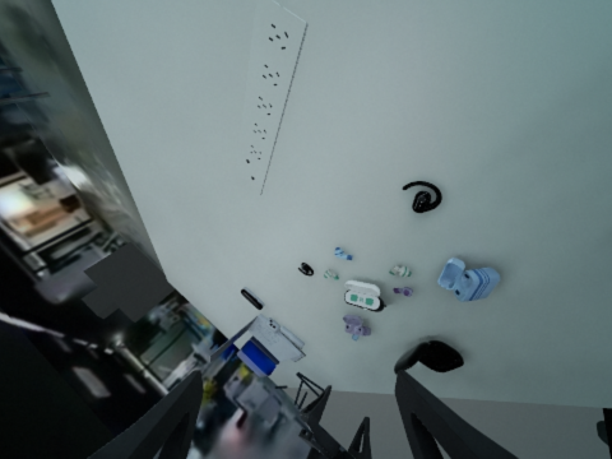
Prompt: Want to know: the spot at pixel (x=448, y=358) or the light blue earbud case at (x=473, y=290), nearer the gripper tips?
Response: the light blue earbud case at (x=473, y=290)

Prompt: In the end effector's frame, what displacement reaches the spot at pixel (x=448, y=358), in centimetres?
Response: 26.6 cm to the right, 23.9 cm down, 24.2 cm forward

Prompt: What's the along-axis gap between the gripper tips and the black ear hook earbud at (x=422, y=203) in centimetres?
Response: 19.1 cm

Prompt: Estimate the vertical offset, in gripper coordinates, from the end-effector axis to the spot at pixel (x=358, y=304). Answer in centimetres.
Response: 16.0 cm down

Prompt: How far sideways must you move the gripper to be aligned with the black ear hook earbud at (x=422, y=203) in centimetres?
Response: 14.9 cm to the right

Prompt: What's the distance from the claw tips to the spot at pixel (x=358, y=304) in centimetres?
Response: 34.9 cm

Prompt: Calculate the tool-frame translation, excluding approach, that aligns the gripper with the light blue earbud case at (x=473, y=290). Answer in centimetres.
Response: 21.1 cm to the right, 5.4 cm down

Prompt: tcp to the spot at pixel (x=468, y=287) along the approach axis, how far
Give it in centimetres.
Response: 16.5 cm

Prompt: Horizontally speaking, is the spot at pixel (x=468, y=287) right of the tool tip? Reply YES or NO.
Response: YES

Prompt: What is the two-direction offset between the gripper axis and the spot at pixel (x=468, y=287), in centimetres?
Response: 20.6 cm to the right, 5.2 cm down

